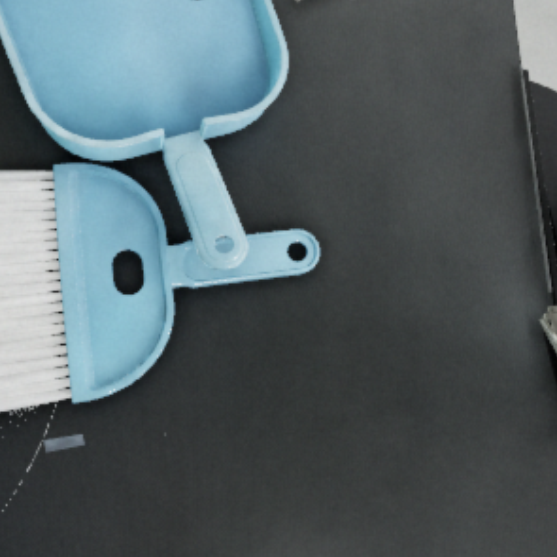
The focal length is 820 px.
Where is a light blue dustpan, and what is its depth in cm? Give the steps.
Location: (148, 72)
Edge pixels: (47, 131), (279, 92)
Span in pixels = sqrt((279 - 47)^2 + (131 - 92)^2) = 235 px
True span ≈ 12.2 cm
Distance from the camera = focal length * true span / span in pixels = 820 * 12.2 / 235 = 42.6 cm
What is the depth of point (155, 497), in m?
0.41
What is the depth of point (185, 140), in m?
0.45
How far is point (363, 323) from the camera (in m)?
0.46
